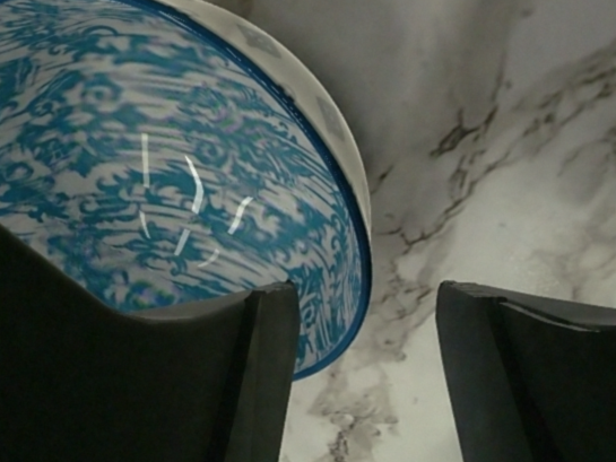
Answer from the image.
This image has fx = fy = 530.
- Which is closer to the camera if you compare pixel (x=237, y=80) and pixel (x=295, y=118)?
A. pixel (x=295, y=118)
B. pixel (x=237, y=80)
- A
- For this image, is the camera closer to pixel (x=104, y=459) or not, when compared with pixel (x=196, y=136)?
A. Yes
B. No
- A
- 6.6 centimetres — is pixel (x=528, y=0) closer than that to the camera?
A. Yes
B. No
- B
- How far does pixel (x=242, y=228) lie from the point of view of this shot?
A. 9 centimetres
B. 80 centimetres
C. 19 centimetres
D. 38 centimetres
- C
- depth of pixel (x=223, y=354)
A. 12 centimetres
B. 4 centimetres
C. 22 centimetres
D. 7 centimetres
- D
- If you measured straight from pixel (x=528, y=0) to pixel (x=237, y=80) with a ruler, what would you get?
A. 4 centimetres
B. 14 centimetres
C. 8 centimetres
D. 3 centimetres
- C
